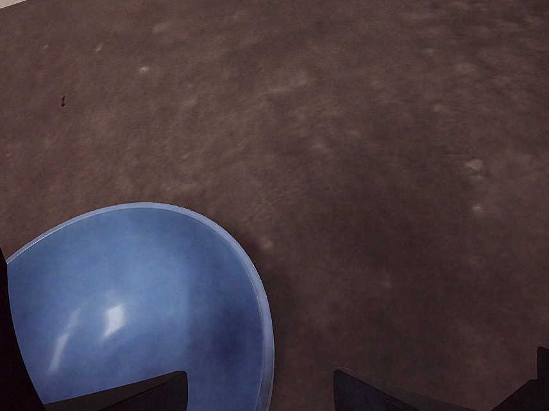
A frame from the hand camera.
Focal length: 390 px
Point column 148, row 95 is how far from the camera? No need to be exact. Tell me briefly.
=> Close to 0.33 meters.
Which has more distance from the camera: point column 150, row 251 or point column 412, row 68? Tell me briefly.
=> The more distant is point column 412, row 68.
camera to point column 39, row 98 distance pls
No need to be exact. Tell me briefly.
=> Maybe 0.36 meters.
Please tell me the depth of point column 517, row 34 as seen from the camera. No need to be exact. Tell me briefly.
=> Estimated at 0.28 meters.
